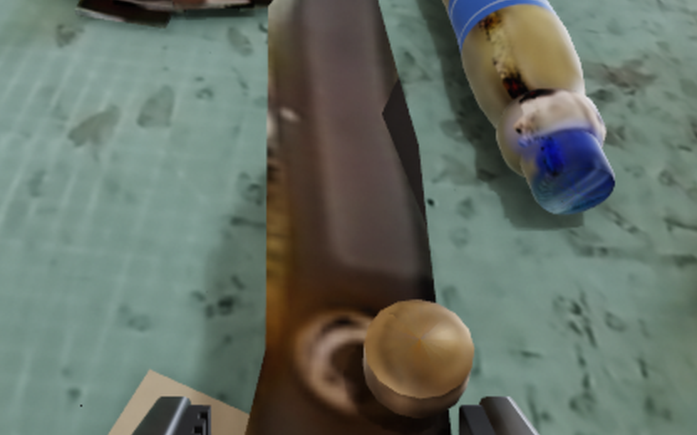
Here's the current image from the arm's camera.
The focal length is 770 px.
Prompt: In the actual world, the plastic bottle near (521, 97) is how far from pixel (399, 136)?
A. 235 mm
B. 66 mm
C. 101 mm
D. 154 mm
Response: D.

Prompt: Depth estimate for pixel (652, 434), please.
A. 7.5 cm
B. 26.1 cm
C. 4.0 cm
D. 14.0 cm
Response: B.

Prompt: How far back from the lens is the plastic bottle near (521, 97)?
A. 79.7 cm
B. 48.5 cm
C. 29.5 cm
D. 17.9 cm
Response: C.

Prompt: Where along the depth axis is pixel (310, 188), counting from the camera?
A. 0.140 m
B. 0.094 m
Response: A.

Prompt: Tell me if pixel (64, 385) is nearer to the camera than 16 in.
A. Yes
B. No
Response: A.

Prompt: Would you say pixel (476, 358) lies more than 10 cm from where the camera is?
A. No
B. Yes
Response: B.

